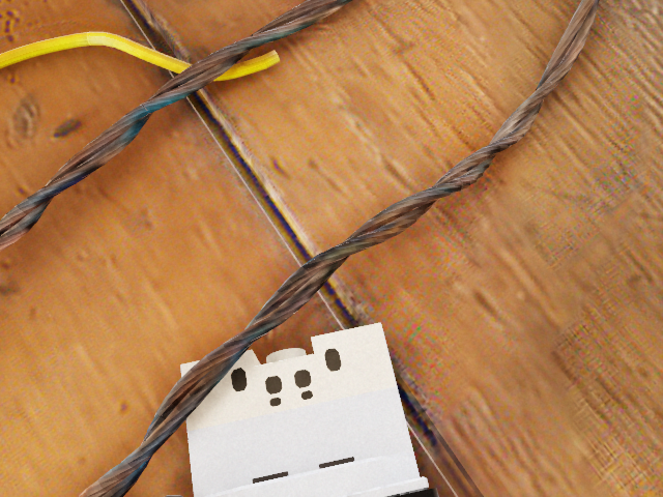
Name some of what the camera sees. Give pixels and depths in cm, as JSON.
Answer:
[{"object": "dark twisted cable", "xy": [572, 47], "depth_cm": 14.0}, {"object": "yellow wire", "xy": [10, 56], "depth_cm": 14.3}]

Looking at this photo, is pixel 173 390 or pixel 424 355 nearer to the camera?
pixel 173 390

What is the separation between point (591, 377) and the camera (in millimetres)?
124

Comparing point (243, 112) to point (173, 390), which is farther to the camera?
point (243, 112)

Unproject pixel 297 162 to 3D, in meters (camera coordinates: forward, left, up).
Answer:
(0.138, 0.007, 0.019)

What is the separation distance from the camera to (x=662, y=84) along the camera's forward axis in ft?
0.469

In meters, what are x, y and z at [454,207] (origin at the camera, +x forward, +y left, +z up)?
(0.135, -0.027, 0.009)

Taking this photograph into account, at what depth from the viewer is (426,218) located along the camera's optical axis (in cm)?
13.4

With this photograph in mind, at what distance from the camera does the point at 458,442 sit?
4.77 inches

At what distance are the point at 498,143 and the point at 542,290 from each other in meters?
0.032

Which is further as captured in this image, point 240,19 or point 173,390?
point 240,19

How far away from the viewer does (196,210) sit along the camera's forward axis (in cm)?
13.5

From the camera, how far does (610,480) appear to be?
0.119 meters

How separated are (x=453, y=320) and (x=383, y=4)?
78 mm

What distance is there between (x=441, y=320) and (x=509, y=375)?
0.056 feet

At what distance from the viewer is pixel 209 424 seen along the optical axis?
0.107 meters

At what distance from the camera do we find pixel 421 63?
0.145 metres

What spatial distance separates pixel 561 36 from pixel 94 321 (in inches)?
4.71
